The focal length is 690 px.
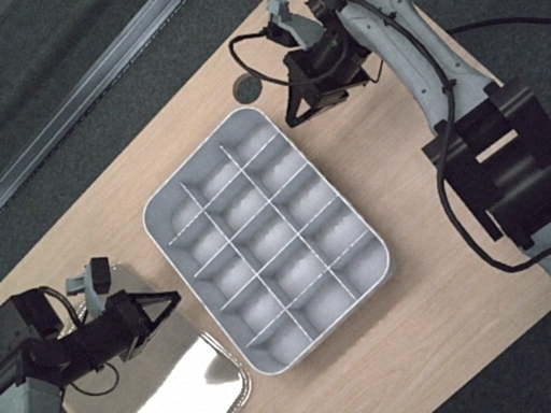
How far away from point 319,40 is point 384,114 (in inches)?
8.08

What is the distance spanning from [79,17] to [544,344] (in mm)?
1457

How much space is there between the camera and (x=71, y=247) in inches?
43.56

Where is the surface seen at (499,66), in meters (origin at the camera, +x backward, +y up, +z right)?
(-1.485, 0.304, 0.486)

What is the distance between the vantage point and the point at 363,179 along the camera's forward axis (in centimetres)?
94.5

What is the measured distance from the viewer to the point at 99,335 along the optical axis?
0.87 m

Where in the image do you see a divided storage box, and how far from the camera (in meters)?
[269, 248], 0.976 meters

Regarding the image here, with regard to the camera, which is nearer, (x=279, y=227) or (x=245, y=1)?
(x=279, y=227)

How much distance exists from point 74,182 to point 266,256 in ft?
3.40

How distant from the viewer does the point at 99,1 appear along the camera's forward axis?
1.90 meters

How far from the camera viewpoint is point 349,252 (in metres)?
0.90

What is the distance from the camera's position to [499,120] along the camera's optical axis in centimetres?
54.4

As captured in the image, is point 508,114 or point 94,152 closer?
point 508,114

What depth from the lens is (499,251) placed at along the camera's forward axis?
869 millimetres

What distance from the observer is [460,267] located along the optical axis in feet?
2.90

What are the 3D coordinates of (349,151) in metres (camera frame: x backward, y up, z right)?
(-0.957, 0.077, 0.103)

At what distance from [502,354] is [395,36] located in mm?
1005

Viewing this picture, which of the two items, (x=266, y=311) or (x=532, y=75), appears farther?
(x=532, y=75)
